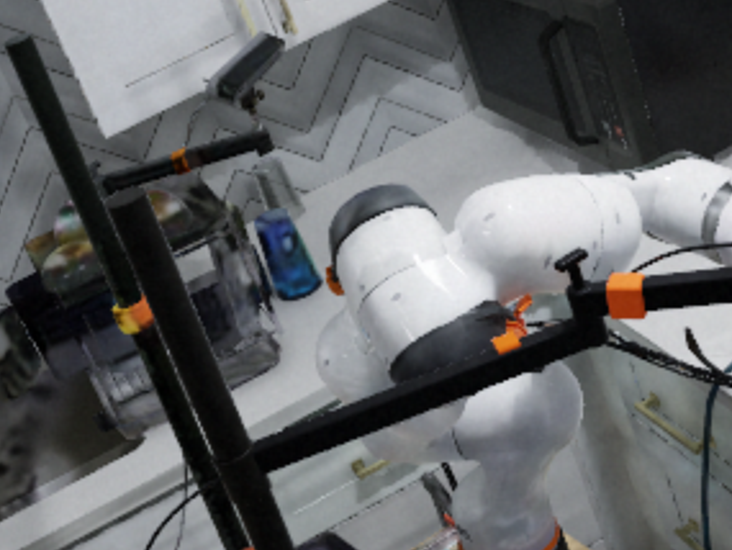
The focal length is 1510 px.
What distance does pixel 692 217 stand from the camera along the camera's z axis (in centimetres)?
155.5

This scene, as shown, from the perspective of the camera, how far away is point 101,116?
225.0cm

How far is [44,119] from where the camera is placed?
163.4cm

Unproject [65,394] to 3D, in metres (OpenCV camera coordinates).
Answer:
(-0.527, 0.209, 2.632)

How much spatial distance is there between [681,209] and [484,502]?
0.389m

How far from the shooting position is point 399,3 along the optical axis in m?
2.727

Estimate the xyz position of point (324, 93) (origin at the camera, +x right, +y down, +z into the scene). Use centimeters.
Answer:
(-7.5, -32.8, 273.1)

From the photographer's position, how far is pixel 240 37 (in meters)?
2.291

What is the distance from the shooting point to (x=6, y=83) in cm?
250.8

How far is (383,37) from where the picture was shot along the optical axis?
2.738 m

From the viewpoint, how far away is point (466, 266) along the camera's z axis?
134.4 cm

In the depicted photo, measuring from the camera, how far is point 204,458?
184.5cm

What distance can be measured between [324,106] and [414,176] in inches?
8.40

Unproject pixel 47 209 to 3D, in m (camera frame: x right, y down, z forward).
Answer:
(-0.553, -0.114, 2.607)
